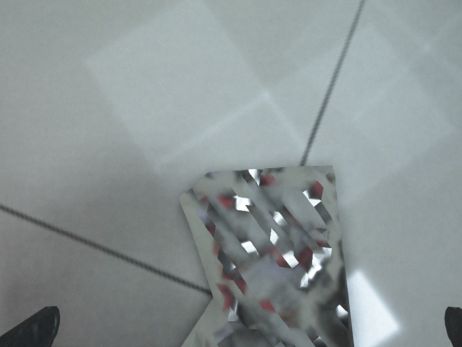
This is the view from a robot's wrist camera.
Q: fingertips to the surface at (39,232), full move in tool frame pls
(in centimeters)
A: Left: 9.4 centimeters, down: 1.5 centimeters, forward: 6.5 centimeters.
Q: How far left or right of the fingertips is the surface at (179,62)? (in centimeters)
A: Left: 3.5 centimeters.
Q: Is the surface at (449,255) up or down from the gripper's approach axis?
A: Down.
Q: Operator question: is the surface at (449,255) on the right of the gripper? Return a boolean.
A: True
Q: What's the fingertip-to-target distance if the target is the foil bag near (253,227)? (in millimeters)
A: 53 millimeters.
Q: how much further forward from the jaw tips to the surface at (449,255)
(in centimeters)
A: 6.0 centimeters.
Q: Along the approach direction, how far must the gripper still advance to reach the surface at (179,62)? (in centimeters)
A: 10.2 centimeters.
